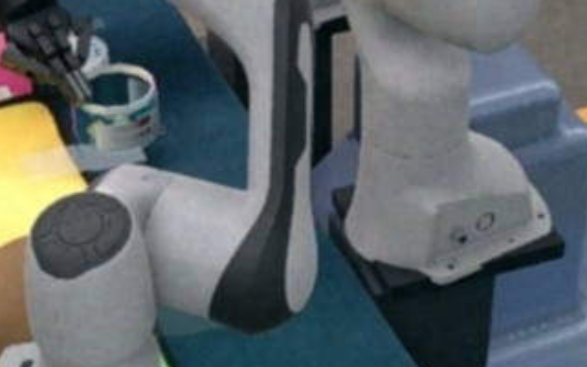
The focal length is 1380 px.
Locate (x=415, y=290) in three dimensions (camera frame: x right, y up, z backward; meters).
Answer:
(0.128, -0.112, -1.459)

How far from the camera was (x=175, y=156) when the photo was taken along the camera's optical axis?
65.00 inches

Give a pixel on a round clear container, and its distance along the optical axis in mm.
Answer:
[110,123], 1581 mm

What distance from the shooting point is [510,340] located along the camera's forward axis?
74.39 inches

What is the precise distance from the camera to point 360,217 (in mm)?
1480

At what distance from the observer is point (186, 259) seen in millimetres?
973

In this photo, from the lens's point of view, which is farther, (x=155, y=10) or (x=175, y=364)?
(x=155, y=10)

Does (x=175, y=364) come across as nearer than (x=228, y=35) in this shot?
No

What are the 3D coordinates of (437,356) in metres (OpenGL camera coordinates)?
(0.161, -0.193, -1.561)

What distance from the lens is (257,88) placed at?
0.96m

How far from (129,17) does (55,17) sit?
1.024 feet

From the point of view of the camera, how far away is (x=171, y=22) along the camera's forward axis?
6.171 ft

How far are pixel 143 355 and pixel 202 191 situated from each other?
123mm

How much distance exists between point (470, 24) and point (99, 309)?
478 mm

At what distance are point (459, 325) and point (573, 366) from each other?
37.8 centimetres

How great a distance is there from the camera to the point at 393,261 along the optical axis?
1468mm

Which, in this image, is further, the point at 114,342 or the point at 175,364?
the point at 175,364

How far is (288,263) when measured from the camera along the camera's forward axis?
967 mm
